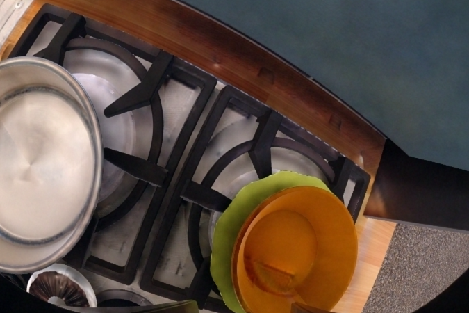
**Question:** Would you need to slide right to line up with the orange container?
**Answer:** Yes

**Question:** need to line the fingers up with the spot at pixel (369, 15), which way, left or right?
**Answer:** Right

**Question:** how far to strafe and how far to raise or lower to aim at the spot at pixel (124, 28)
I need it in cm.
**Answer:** Left by 8.7 centimetres, up by 13.2 centimetres

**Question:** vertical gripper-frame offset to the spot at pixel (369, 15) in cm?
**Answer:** Up by 11.2 centimetres

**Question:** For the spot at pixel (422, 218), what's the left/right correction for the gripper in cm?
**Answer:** Right by 12.8 centimetres

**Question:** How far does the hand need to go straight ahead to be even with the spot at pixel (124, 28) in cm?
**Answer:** About 10.0 centimetres

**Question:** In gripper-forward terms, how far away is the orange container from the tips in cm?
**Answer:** About 5.2 centimetres

